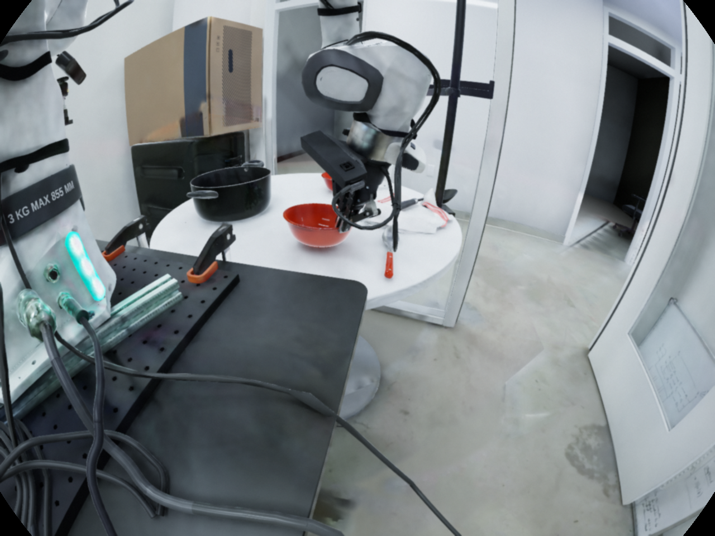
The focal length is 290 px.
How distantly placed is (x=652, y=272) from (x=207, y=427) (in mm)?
1592

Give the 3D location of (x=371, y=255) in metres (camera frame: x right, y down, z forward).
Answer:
(0.030, -0.027, 0.614)

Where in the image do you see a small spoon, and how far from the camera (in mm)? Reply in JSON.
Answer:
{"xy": [390, 269], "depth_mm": 543}

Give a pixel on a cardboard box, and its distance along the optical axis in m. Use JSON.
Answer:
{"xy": [225, 84], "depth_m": 0.912}

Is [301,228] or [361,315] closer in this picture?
[361,315]

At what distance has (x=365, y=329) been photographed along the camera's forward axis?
1.46m

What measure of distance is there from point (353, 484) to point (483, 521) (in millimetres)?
473

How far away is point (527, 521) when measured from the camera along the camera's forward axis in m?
0.61

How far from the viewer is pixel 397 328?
4.844 feet

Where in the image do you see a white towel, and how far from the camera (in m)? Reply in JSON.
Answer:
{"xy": [409, 216], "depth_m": 0.762}

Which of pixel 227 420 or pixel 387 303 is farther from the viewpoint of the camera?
pixel 387 303

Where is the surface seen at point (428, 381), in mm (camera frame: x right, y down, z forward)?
(312, 499, 1190)

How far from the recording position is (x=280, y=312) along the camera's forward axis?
299mm

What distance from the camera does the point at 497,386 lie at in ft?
3.78

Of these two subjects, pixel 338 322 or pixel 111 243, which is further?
pixel 111 243

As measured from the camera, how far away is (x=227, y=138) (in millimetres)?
1131

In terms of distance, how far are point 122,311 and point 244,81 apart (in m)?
1.18

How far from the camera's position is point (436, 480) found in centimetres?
79.9

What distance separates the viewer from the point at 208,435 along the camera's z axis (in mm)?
172

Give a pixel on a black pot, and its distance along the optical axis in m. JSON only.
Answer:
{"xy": [237, 195], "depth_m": 0.690}

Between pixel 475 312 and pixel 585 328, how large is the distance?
822 millimetres
